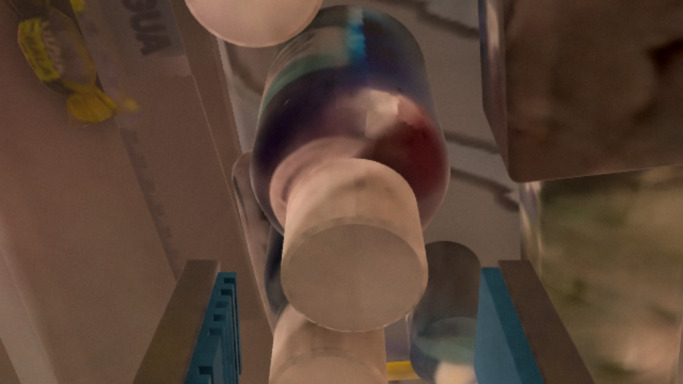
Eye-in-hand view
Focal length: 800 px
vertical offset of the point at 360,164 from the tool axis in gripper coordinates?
Up 0.021 m.

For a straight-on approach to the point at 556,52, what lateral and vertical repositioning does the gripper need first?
Right 0.047 m, up 0.035 m.

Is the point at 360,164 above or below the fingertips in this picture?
Above.

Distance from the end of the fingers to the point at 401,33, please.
0.099 m.

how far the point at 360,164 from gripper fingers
0.031 m.

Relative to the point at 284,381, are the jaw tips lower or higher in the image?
Higher.

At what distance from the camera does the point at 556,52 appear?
0.184 m.

